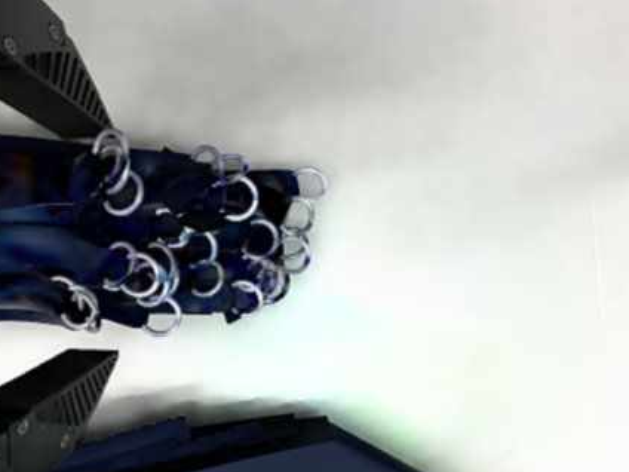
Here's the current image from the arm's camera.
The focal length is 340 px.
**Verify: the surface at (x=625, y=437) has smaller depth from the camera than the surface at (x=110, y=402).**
no

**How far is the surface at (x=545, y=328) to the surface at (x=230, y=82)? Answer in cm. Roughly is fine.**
24 centimeters

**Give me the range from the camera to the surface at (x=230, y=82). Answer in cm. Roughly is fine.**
21 centimeters

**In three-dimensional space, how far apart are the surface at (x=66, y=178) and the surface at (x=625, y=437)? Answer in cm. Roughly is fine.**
36 centimeters

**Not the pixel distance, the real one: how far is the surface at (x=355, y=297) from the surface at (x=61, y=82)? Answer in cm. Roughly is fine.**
18 centimeters

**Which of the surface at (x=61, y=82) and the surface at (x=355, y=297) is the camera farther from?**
the surface at (x=355, y=297)

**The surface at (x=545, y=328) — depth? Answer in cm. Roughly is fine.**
24 centimeters

